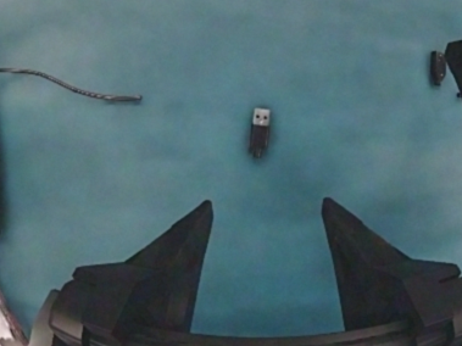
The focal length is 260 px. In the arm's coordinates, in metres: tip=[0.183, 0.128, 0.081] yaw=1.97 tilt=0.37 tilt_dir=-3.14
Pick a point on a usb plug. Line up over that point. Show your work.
Usb plug: at (263, 133)
Where the gripper would land: (251, 183)
Gap right in the picture ≈ 0.009 m
Gap up in the picture ≈ 0.040 m
Picture right, in the arm's axes = (cos(yaw), sin(yaw)) = (cos(1.97), sin(1.97)) = (-0.389, 0.921)
Picture up, in the arm's axes = (-sin(yaw), cos(yaw)) = (-0.921, -0.389)
Move = gap right · picture right + gap up · picture up = 0.009 · (-0.389, 0.921) + 0.040 · (-0.921, -0.389) = (-0.040, -0.007) m
Goal = tip + move = (0.183, 0.128) + (-0.040, -0.007) = (0.143, 0.121) m
Length of the move = √((-0.040)² + (-0.007)²) = 0.041 m
Lined up before moving (within 0.02 m)? 0.041 ≥ 0.02, so no
